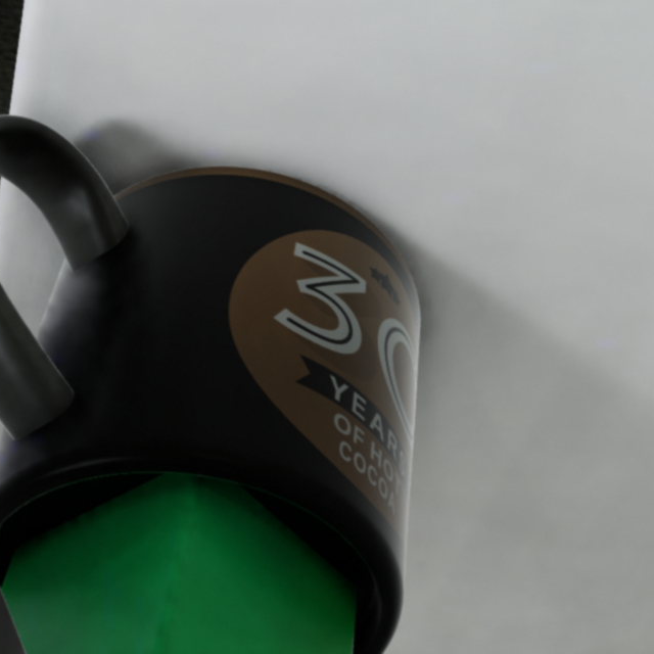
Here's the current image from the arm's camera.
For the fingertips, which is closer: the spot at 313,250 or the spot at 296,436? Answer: spot at 296,436
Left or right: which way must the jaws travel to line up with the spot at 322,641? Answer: left
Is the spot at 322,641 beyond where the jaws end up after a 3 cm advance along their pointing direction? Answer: yes
